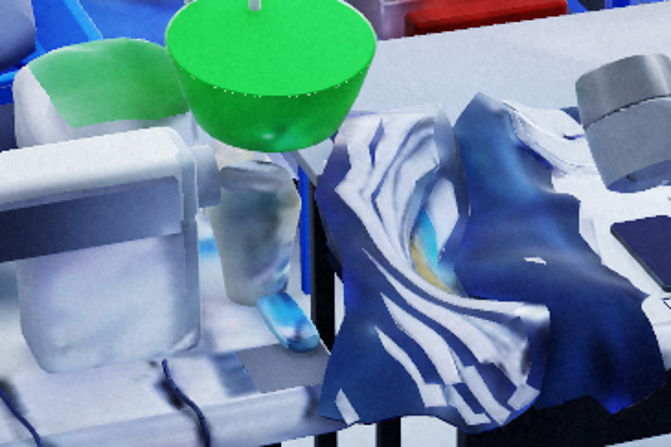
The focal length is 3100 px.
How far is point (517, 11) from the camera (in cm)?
471.1
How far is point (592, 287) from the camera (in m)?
3.304
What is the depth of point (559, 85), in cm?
391.9
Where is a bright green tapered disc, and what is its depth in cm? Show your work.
Pixel: (258, 91)
Opposite edges: (176, 76), (365, 76)
Size in the image = 365 - 176 = 189 px
Real size ≈ 20.3 cm
Depth = focal length × real size / size in the image = 3100 × 20.3 / 189 = 333.0 cm
